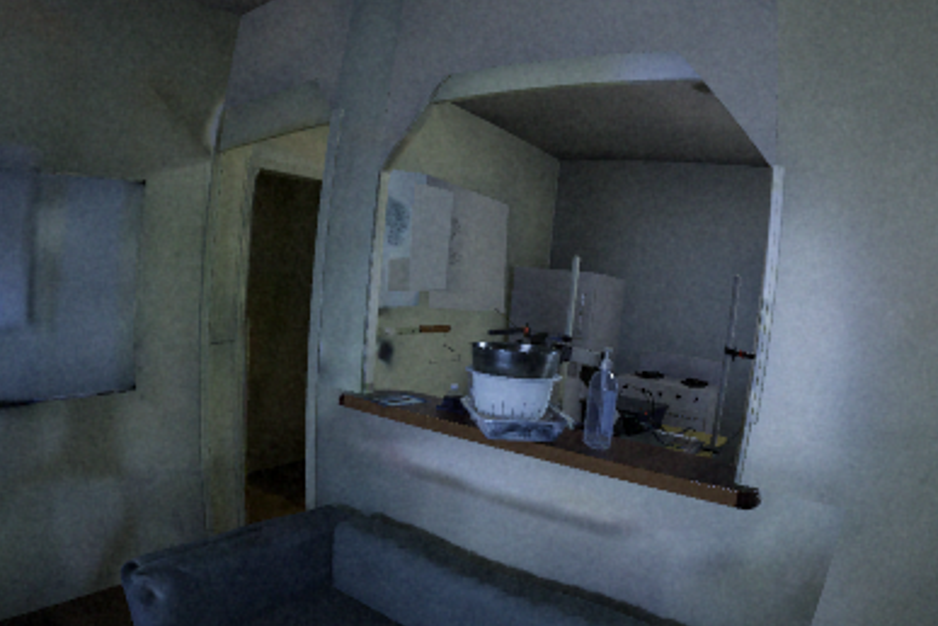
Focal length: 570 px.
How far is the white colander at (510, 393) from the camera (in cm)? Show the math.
Real span: about 21.1 cm
Opposite edges: (472, 389), (549, 398)
Span in pixels = sqrt((549 - 472)^2 + (398 - 389)^2) = 78 px
Depth = focal length * real span / span in pixels = 570 * 21.1 / 78 = 154.2 cm
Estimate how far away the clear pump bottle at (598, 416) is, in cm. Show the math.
Real span: about 20.9 cm
Opposite edges: (595, 448), (605, 369)
Span in pixels = sqrt((605 - 595)^2 + (448 - 369)^2) = 80 px
Depth = focal length * real span / span in pixels = 570 * 20.9 / 80 = 148.9 cm
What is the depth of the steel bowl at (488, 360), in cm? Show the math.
Real span: about 23.1 cm
Opposite edges: (472, 360), (559, 360)
Span in pixels = 559 - 472 = 87 px
Depth = focal length * real span / span in pixels = 570 * 23.1 / 87 = 151.3 cm
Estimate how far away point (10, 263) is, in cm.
157.7
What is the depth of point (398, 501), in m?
1.862
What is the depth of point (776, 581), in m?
1.253
